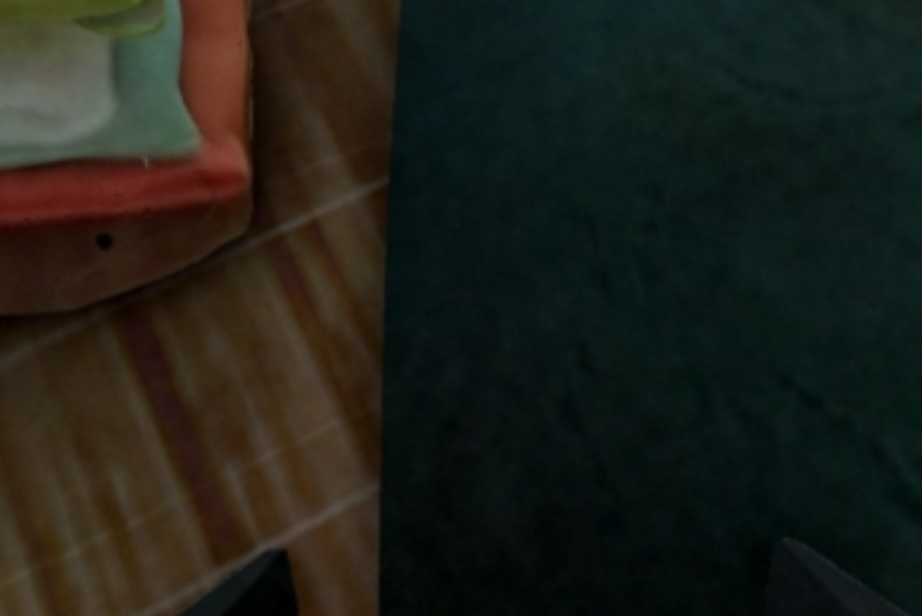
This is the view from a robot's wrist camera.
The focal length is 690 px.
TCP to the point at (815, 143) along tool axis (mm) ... 60
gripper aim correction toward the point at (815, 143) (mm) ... right 58; up 54
